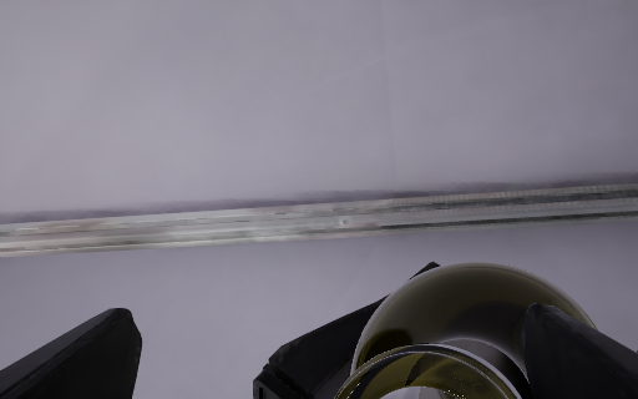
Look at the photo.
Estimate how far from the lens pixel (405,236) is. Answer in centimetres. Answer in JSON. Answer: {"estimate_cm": 72}
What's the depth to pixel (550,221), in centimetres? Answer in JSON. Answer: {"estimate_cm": 68}
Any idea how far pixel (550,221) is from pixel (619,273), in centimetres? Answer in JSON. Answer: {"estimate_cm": 8}
